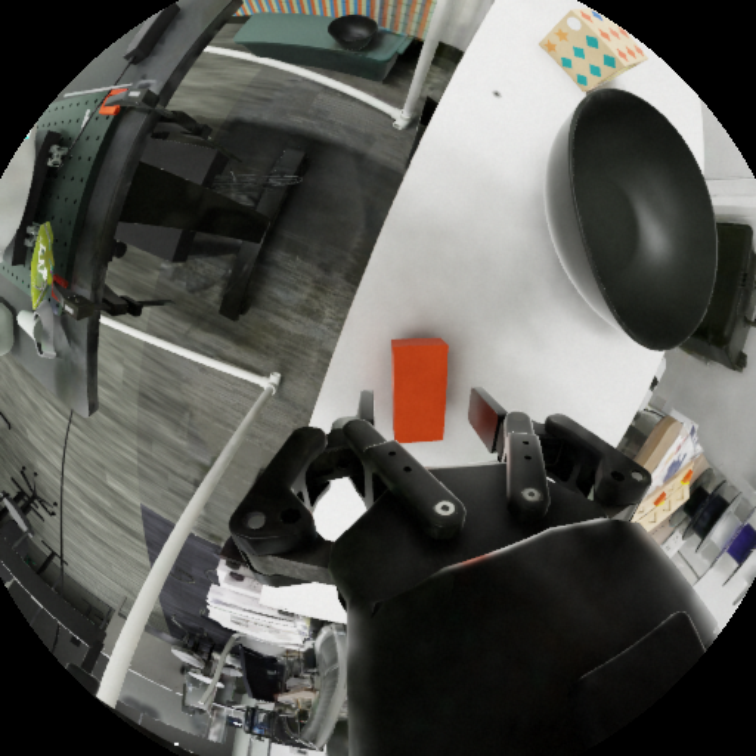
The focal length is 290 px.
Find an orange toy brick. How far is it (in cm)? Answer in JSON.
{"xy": [423, 414], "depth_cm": 18.0}
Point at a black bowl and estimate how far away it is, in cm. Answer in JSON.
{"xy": [632, 266], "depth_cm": 16.5}
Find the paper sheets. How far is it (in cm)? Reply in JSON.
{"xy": [248, 622], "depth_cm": 63.5}
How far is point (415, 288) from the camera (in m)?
0.177
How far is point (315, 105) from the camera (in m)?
0.725
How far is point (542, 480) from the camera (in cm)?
7.3
